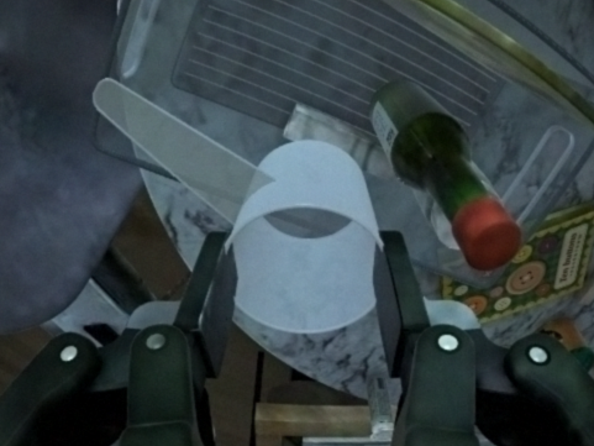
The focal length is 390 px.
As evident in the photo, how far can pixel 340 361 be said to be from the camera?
0.467 meters

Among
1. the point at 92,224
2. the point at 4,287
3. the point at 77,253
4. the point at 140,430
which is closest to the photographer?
the point at 140,430

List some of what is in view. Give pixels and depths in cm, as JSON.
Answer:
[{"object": "white translucent measuring scoop", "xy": [303, 247], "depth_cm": 15.4}, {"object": "thin yellow-green slab", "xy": [442, 10], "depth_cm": 11.3}, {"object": "green bottle", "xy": [415, 136], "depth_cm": 19.4}]

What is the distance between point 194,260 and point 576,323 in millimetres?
517

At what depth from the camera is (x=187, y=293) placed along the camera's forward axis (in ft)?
0.280

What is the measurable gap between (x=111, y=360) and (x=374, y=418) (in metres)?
0.436

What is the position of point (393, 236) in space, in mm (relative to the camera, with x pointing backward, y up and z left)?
(-102, -4, -26)

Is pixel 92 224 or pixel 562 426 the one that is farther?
pixel 92 224

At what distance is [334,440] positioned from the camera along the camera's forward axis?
0.645 metres

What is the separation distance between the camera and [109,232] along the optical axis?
1.891ft

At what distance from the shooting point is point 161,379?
63 millimetres

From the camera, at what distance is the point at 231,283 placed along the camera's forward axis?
0.109 metres

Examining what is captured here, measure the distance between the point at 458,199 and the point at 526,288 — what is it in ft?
1.033

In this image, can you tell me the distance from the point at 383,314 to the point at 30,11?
2.344 ft

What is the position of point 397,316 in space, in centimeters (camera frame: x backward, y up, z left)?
(-8.1, -2.1, -2.2)

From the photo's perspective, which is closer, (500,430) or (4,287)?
(500,430)

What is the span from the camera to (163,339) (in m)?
0.071

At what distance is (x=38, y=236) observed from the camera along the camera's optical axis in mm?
508
